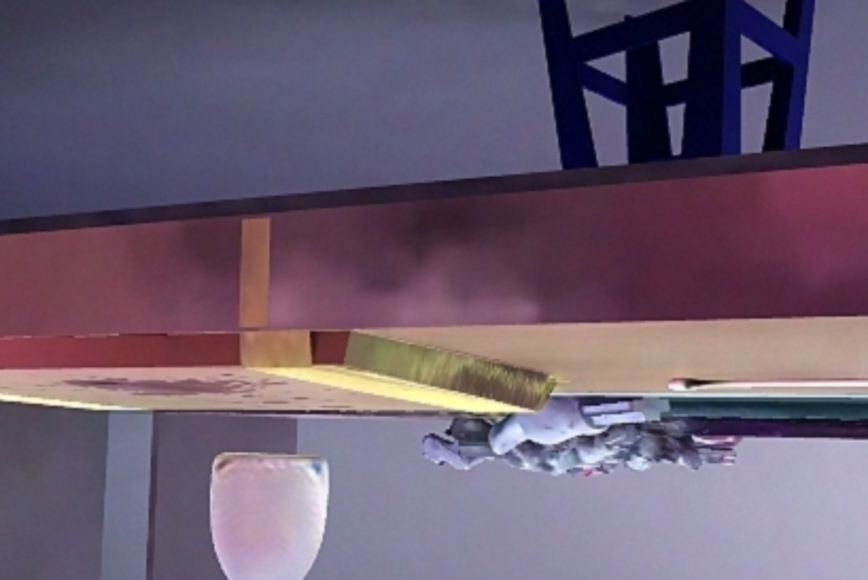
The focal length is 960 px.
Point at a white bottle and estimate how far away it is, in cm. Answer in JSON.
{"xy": [274, 508], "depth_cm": 39.0}
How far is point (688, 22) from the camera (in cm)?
145.6
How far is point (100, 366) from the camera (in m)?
0.22
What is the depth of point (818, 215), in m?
0.16
